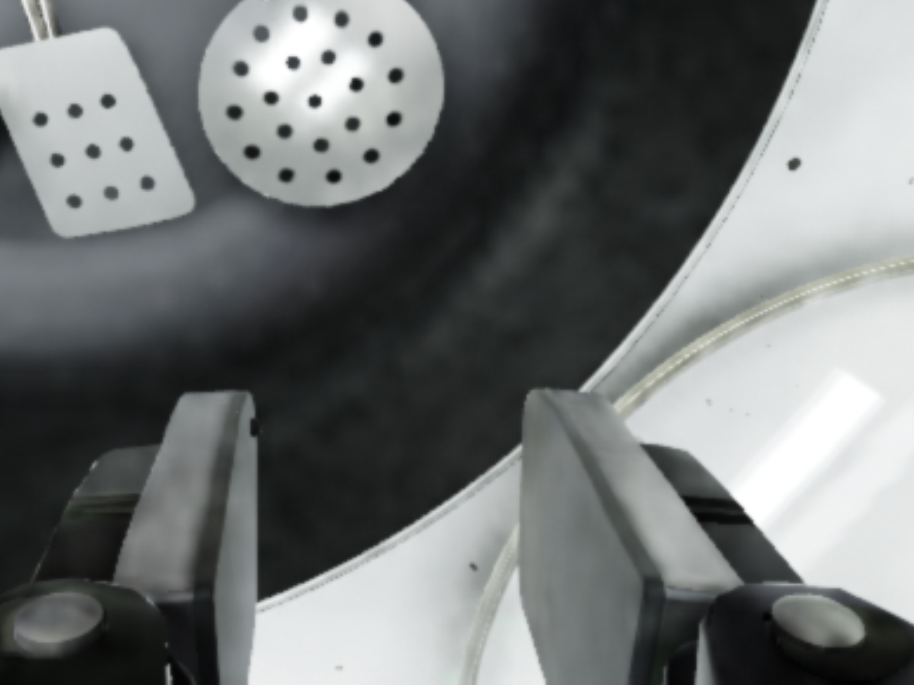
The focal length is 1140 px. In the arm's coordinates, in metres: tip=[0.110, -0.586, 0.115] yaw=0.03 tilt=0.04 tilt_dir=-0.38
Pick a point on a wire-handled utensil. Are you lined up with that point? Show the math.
Wire-handled utensil: pixel (414, 128)
Going straight down, the gripper lands at: (325, 193)
Gap right in the image: about 0.018 m
Gap up in the image: about 0.016 m
Image right, in the arm's axes = (cos(yaw), sin(yaw)) = (cos(0.03), sin(0.03)) = (1.000, 0.030)
Image up, in the arm's axes = (-sin(yaw), cos(yaw)) = (-0.030, 1.000)
Move = gap right * image right + gap up * image up = 0.018 * (1.000, 0.030) + 0.016 * (-0.030, 1.000) = (0.018, 0.017) m
Goal = tip + move = (0.110, -0.586) + (0.018, 0.017) = (0.128, -0.569) m
Distance to move = sqrt(0.018^2 + 0.017^2) = 0.025 m
Lined up (within 0.02 m)? 0.025 >= 0.02, so no
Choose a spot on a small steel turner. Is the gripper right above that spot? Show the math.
Small steel turner: pixel (81, 81)
Going straight down, the gripper lands at: (325, 193)
Gap right in the image: about -0.050 m
Gap up in the image: about 0.025 m
Image right, in the arm's axes = (cos(yaw), sin(yaw)) = (cos(0.03), sin(0.03)) = (1.000, 0.030)
Image up, in the arm's axes = (-sin(yaw), cos(yaw)) = (-0.030, 1.000)
Move = gap right * image right + gap up * image up = -0.050 * (1.000, 0.030) + 0.025 * (-0.030, 1.000) = (-0.051, 0.024) m
Goal = tip + move = (0.110, -0.586) + (-0.051, 0.024) = (0.059, -0.562) m
Distance to move = sqrt((-0.051)^2 + 0.024^2) = 0.056 m
Lined up (within 0.02 m)? 0.056 >= 0.02, so no
